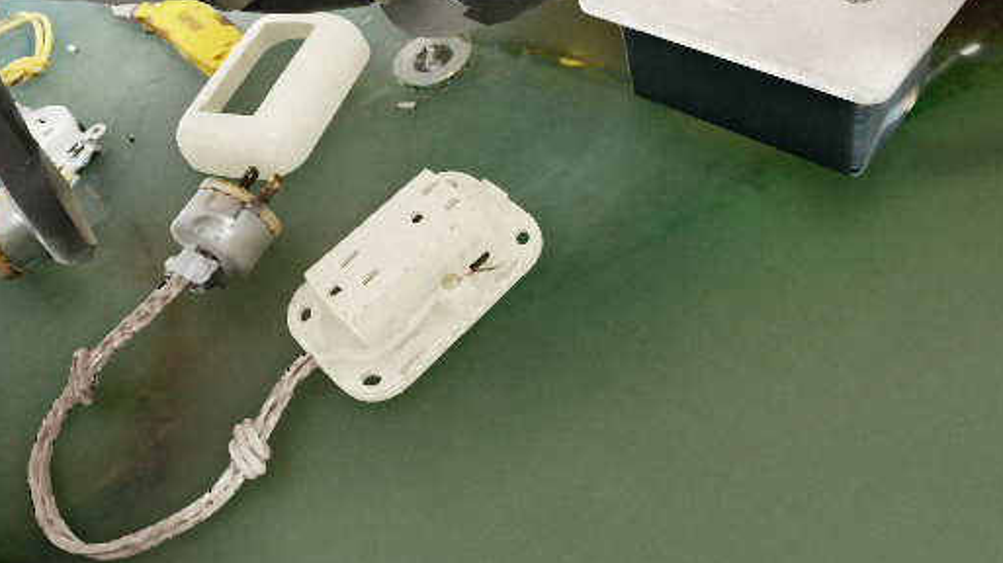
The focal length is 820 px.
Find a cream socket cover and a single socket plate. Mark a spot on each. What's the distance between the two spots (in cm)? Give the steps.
Cream socket cover: at (290, 120), depth ~ 35.4 cm
Single socket plate: at (698, 38), depth ~ 26.7 cm
Difference in the image plane ~ 15.7 cm
Depth difference = 35.4 - 26.7 = 8.7 cm
Straight-line distance = sqrt(difference in the image plane**2 + depth difference**2) = sqrt(15.7**2 + 8.7**2) = 17.9 cm
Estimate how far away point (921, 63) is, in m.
0.280
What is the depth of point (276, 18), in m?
0.395
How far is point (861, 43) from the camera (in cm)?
24.6
